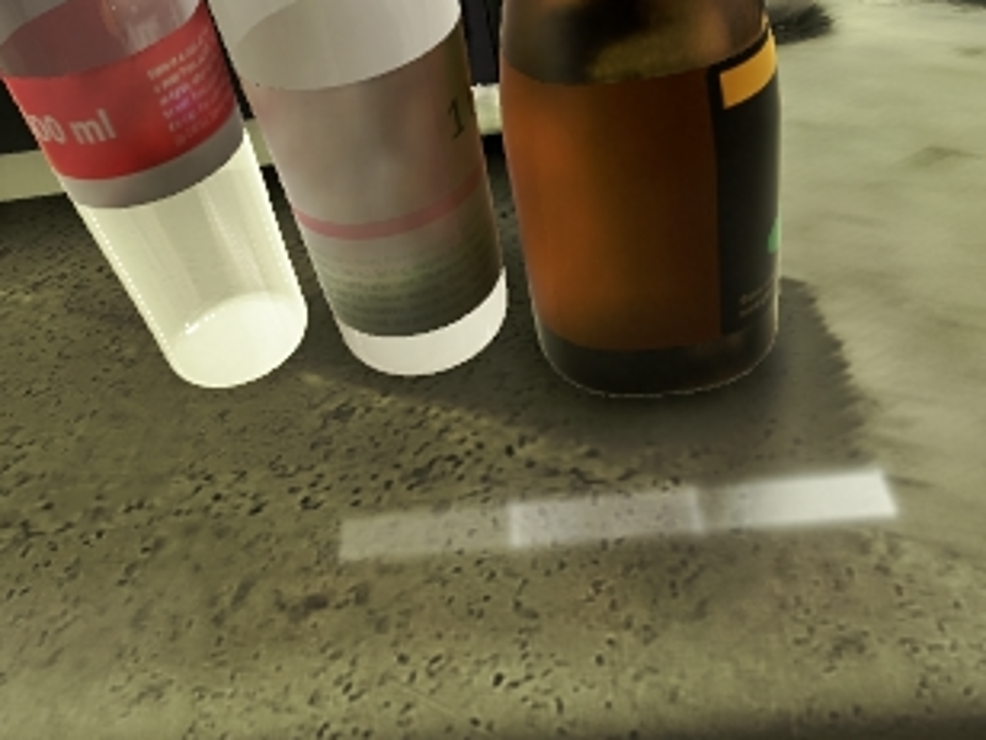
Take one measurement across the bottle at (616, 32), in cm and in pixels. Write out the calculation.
Actual size ≈ 6.6 cm
Opposite edges: (500, 52), (764, 8)
Size in pixels = √((764 - 500)² + (52 - 8)²) = 268 px
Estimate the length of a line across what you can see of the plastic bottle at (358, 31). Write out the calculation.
Actual size ≈ 6.2 cm
Opposite edges: (234, 63), (457, 6)
Size in pixels = √((457 - 234)² + (63 - 6)²) = 230 px
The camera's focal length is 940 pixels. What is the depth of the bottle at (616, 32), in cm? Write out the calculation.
Distance = focal length · actual size / size in pixels = 940 · 6.6 / 268 = 23.1 cm
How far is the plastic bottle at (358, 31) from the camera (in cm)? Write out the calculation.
Distance = focal length · actual size / size in pixels = 940 · 6.2 / 230 = 25.3 cm
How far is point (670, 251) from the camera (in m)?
0.251
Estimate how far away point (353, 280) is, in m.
0.288
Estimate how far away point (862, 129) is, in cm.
37.9
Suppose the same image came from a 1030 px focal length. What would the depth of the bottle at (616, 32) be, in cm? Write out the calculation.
Distance = focal length · actual size / size in pixels = 1030 · 6.6 / 268 = 25.4 cm
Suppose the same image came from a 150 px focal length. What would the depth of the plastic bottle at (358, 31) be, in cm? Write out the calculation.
Distance = focal length · actual size / size in pixels = 150 · 6.2 / 230 = 4.0 cm
